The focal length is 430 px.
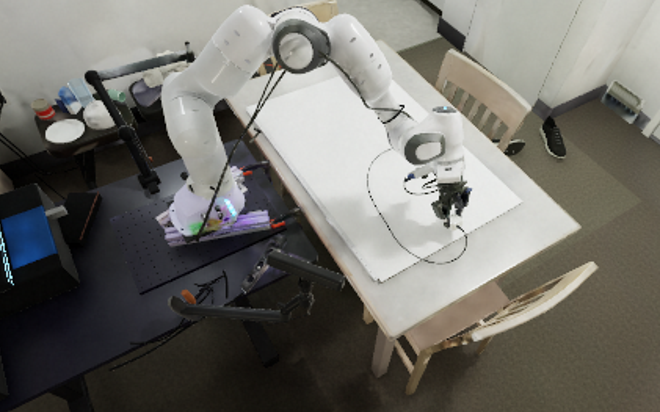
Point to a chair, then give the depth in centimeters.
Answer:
(469, 312), 146.5 centimeters

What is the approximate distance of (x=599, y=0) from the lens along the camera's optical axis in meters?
2.24

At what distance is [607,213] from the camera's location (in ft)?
7.55

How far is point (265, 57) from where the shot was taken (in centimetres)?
102.7

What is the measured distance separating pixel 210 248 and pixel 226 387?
2.558 ft

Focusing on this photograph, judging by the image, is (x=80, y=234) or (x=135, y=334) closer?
(x=135, y=334)

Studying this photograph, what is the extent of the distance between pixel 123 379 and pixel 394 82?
1679mm

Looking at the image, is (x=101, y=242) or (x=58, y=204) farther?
(x=58, y=204)

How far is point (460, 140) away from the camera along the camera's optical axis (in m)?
1.13

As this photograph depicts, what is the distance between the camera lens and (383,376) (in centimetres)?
176.4

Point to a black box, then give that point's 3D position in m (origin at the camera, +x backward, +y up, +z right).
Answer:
[25,242], at (-1.245, -0.111, -0.816)

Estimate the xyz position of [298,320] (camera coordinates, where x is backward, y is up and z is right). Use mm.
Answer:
(-1951, -543, -135)

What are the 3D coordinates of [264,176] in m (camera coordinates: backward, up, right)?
(-1.528, 0.090, -0.216)

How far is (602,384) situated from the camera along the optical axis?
1696 mm

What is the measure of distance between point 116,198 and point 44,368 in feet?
1.85

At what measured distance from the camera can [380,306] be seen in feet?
3.83

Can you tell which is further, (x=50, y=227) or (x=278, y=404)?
(x=278, y=404)

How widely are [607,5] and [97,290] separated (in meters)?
2.68

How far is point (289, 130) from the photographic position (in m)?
1.62
